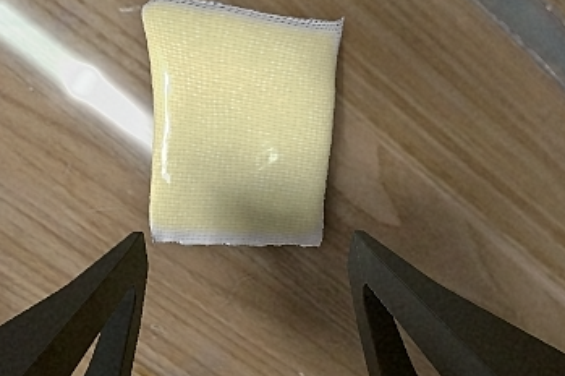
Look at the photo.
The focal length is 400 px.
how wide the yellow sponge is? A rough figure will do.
around 0.07 m
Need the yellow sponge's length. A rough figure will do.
around 0.10 m
